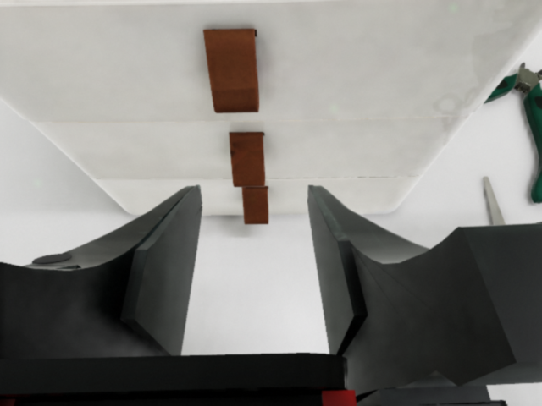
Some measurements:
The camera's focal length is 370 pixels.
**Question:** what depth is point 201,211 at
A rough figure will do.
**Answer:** 15 cm

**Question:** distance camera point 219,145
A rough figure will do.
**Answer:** 23 cm

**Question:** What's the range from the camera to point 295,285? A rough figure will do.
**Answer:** 33 cm

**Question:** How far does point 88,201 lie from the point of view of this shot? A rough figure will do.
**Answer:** 36 cm

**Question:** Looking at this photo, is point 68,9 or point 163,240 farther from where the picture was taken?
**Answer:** point 68,9

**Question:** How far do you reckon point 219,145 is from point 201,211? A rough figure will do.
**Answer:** 9 cm

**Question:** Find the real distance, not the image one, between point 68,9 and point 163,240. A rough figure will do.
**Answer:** 10 cm

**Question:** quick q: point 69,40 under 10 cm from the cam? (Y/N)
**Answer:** N

